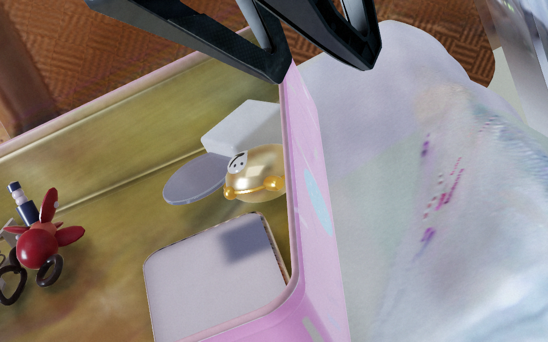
Hey, which is nearer the camera, pixel (146,163) or pixel (228,307)? -> pixel (228,307)
Depth of pixel (298,280) from the viewer in inches? -> 11.3 inches
Relative to the camera, is pixel (44,272) nearer than pixel (284,261)? (yes/no) -> no
Which sits closer to the camera, pixel (269,111) or pixel (11,70), in this frame? -> pixel (269,111)
